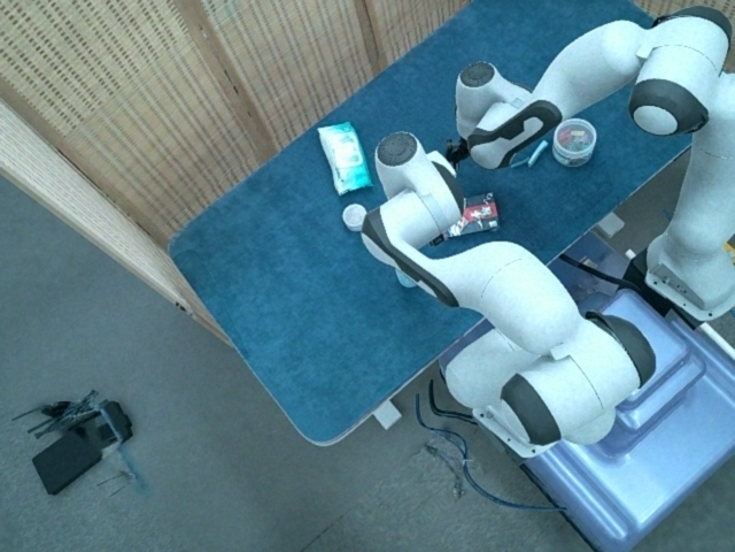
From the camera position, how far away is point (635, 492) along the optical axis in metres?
1.839

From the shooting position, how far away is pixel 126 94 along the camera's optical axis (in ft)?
6.282

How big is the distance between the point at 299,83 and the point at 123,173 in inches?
25.99

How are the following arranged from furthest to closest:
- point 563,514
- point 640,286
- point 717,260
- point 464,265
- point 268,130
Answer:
point 268,130
point 563,514
point 640,286
point 717,260
point 464,265

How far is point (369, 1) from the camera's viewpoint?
2308 millimetres

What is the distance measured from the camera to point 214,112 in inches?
87.03

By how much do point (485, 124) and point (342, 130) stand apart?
1.838 ft

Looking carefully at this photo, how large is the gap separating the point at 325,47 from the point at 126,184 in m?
0.774

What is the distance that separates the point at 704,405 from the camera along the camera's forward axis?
1.885 meters

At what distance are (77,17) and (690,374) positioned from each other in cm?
162.5

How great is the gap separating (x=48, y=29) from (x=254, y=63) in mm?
680

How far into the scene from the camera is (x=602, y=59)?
1136mm

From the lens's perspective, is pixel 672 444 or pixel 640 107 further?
pixel 672 444

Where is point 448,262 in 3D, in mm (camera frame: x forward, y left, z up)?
(1055, -119, 19)

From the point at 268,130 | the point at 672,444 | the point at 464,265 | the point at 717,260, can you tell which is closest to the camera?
the point at 464,265

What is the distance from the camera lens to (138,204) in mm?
2230

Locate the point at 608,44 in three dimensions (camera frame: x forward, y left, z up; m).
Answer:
(1.125, -0.377, 0.363)

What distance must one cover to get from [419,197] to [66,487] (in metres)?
1.910

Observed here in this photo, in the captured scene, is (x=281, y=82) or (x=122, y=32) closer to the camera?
(x=122, y=32)

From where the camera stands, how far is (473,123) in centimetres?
151.6

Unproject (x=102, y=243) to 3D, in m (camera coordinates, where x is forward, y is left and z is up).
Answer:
(1.453, 0.536, 0.066)

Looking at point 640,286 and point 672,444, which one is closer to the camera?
point 640,286

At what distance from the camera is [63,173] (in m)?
1.681
